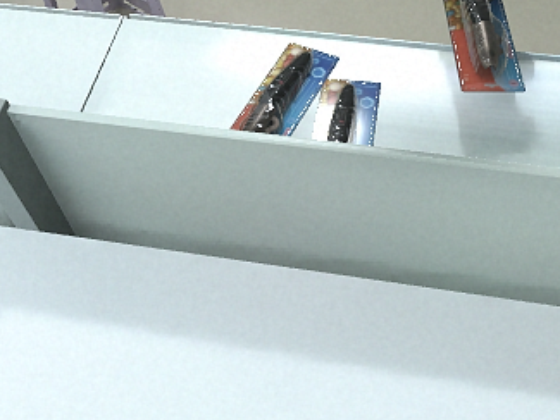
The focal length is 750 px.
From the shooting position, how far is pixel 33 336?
789 mm

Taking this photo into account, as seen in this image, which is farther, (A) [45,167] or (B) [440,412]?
(A) [45,167]

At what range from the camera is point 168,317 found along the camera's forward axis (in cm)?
79.1

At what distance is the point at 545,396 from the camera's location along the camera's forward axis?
2.347 ft

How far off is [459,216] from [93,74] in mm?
527

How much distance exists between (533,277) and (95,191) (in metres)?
0.503

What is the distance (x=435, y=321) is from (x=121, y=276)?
34.2 centimetres

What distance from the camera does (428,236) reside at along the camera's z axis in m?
0.799

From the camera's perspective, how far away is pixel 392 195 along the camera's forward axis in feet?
2.464

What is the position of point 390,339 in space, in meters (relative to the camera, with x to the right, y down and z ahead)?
(0.113, 0.133, 0.759)

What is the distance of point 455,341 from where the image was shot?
754 millimetres

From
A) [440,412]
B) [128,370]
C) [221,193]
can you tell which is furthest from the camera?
[221,193]

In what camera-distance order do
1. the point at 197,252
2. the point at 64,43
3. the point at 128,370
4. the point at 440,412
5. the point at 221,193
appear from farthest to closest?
the point at 64,43
the point at 197,252
the point at 221,193
the point at 128,370
the point at 440,412

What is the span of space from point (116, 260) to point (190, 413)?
202 millimetres

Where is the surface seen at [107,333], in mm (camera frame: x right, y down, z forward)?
(-181, 130, 785)

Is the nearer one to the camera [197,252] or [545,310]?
[545,310]

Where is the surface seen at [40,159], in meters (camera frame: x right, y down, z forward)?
(-0.264, -0.056, 0.828)

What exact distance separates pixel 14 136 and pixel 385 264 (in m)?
0.430

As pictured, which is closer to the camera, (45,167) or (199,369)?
(199,369)

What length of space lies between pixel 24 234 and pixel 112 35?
0.330 m

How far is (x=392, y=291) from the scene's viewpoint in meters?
0.790

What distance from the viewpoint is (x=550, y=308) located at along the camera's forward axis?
76.7 cm

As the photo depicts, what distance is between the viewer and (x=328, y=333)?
2.521 ft
